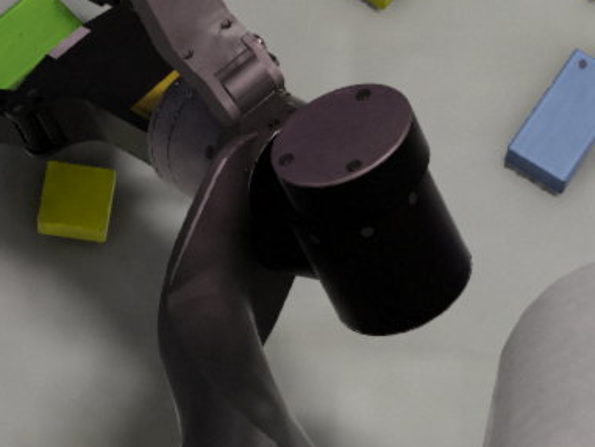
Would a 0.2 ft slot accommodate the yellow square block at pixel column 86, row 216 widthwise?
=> yes
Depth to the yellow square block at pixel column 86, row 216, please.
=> 5.2 ft
